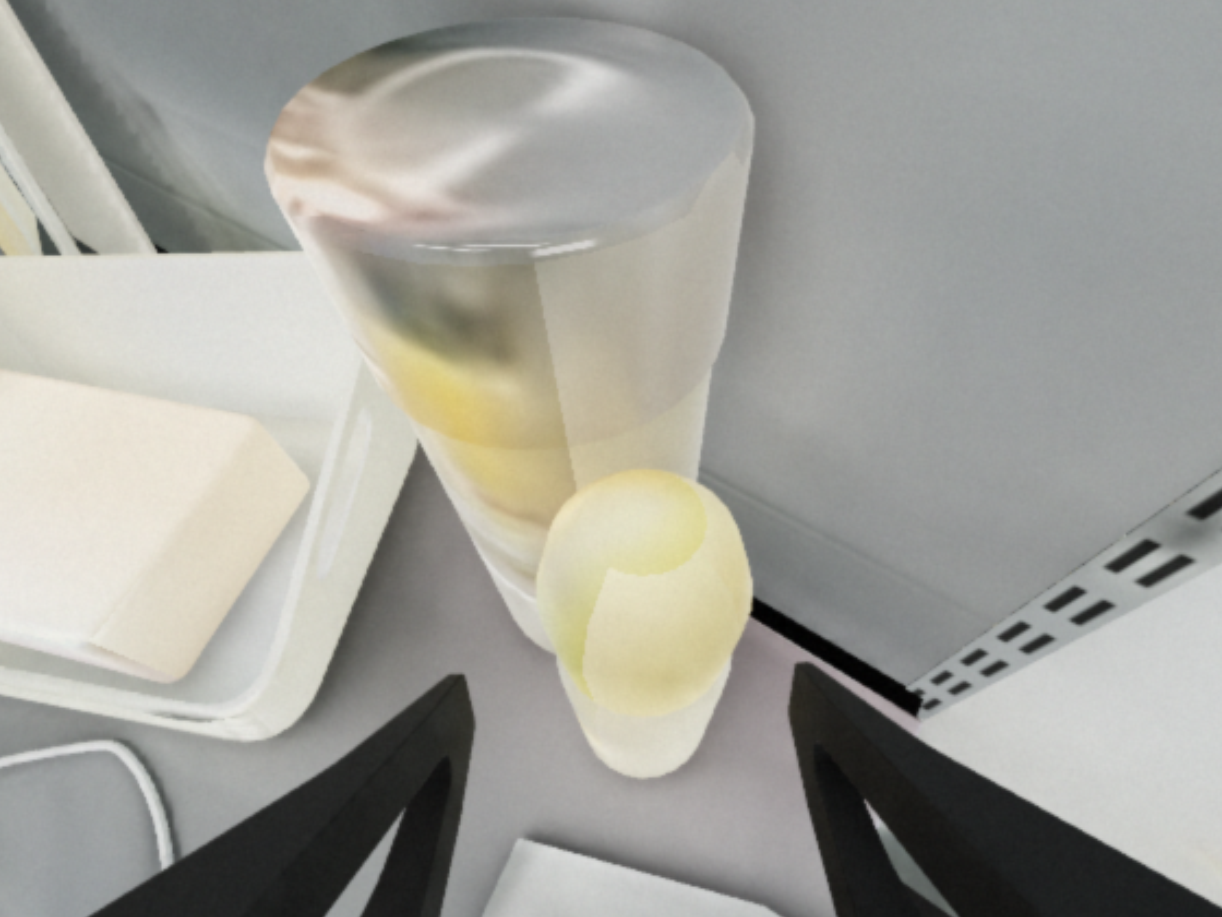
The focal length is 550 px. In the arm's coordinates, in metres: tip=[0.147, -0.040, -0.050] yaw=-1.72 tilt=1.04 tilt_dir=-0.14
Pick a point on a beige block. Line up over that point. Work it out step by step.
Beige block: pixel (55, 564)
Where the gripper would land: (634, 733)
Offset right in the picture: about -0.214 m
Offset up in the picture: about 0.073 m
Picture right, in the arm's axes = (cos(yaw), sin(yaw)) = (cos(-1.72), sin(-1.72)) = (-0.149, -0.989)
Picture up, in the arm's axes = (-sin(yaw), cos(yaw)) = (0.989, -0.149)
Move = offset right * picture right + offset up * picture up = -0.214 * (-0.149, -0.989) + 0.073 * (0.989, -0.149) = (0.104, 0.201) m
Goal = tip + move = (0.147, -0.040) + (0.104, 0.201) = (0.251, 0.161) m
Length of the move = sqrt(0.104^2 + 0.201^2) = 0.226 m
Lined up already (within 0.02 m)? 0.226 >= 0.02, so no
